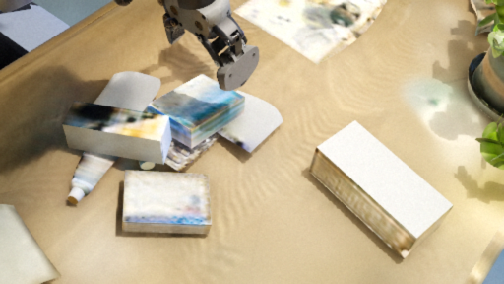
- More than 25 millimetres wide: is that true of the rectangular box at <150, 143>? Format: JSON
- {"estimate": true}
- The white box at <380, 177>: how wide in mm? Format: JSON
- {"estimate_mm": 89}
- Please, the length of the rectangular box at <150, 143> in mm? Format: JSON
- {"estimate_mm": 128}
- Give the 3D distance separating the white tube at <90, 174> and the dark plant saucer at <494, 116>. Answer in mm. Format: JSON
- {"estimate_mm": 577}
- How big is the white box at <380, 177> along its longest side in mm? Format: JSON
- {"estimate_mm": 167}
